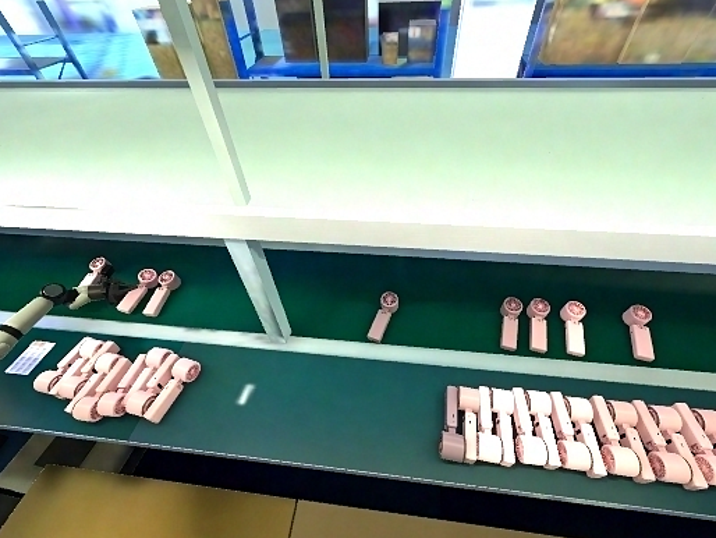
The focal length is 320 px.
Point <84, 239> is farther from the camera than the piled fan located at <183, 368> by 22.0 inches.
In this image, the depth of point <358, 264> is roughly 51.9 inches.
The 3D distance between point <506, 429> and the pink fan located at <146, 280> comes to 51.1 inches.
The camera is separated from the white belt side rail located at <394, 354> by 40.0 inches.
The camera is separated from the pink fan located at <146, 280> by 48.3 inches.
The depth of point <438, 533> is 32.5 inches.
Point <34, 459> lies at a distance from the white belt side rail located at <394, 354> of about 65.0 inches.
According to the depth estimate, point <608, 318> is 42.7 inches from the camera.
